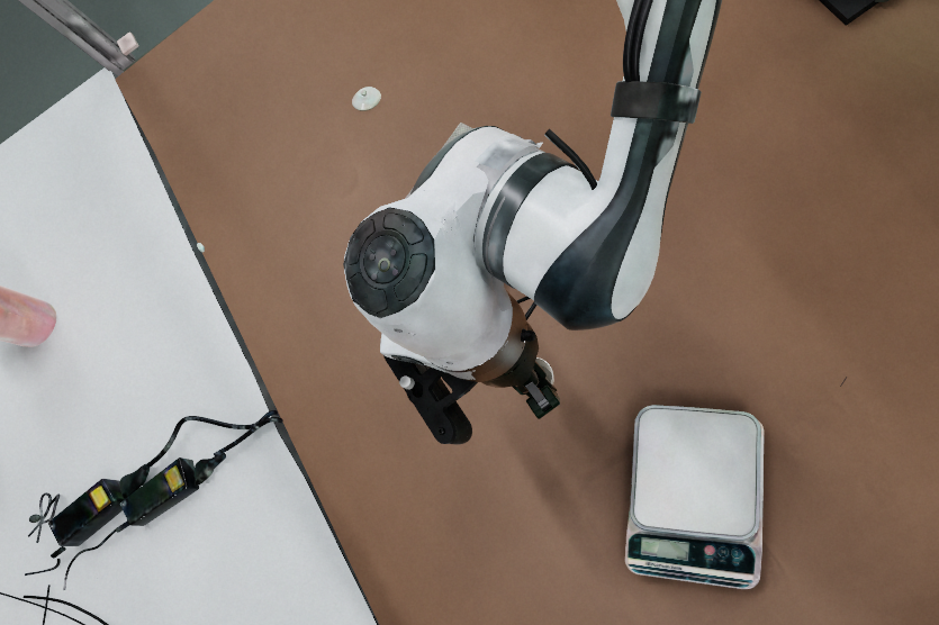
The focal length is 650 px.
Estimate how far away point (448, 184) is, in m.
0.441
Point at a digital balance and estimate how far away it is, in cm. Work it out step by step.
Pixel: (683, 486)
Edges: (691, 582), (704, 408)
Size in the image = √((704 − 691)² + (582 − 408)²) = 174 px
Actual size ≈ 19.8 cm
Depth = focal length × actual size ÷ size in the image = 650 × 19.8 ÷ 174 = 74.0 cm
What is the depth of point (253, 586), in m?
0.876
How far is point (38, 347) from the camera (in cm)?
104.6
